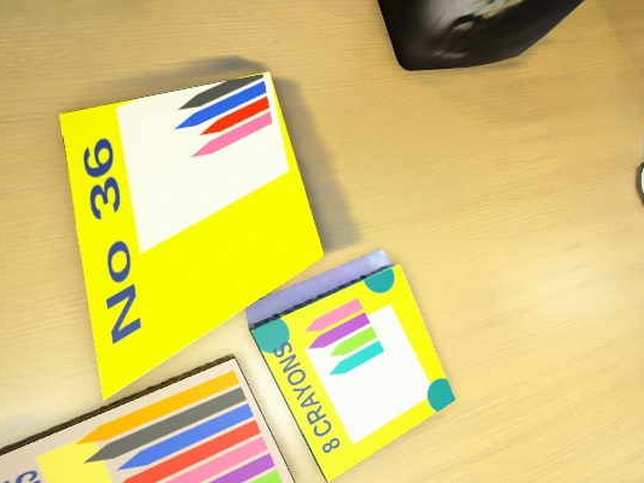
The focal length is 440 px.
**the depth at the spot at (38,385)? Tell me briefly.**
361 mm, roughly.

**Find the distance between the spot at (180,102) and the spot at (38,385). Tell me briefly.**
My estimate is 261 mm.

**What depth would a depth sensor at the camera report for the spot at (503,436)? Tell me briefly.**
Estimated at 457 mm.

